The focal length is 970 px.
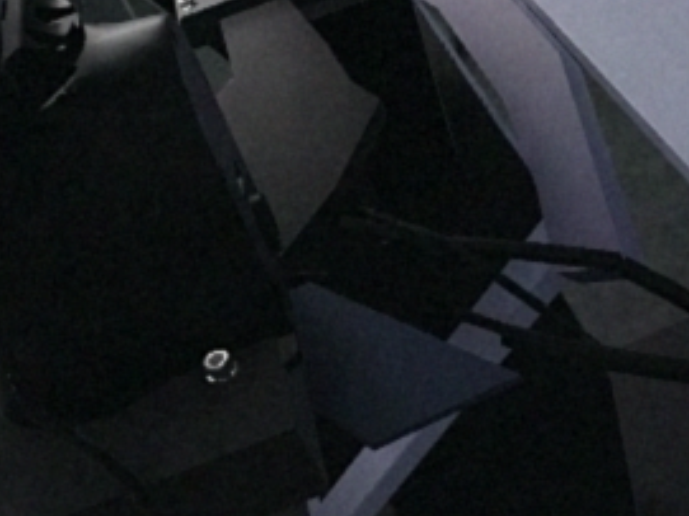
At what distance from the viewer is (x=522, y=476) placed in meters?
0.661

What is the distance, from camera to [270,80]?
45.0cm

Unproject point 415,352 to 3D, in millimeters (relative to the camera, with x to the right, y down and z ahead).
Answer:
(22, 28, 288)

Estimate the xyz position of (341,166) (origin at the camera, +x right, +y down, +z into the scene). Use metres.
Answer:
(0.000, -0.035, 0.378)

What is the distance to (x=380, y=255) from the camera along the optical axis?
0.553 m

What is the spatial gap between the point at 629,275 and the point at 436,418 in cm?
9.1

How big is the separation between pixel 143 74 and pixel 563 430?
48.1 cm

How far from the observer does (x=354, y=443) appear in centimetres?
55.7

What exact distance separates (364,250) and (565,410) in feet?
0.636

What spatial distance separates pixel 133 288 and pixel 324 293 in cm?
8.8

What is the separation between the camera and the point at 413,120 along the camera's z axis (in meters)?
0.549

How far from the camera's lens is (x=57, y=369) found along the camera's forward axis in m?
0.251

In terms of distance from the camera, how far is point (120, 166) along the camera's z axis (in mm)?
230

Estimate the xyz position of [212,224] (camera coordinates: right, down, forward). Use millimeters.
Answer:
(-32, -8, 241)

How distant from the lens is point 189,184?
0.234 m

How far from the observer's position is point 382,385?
11.11 inches
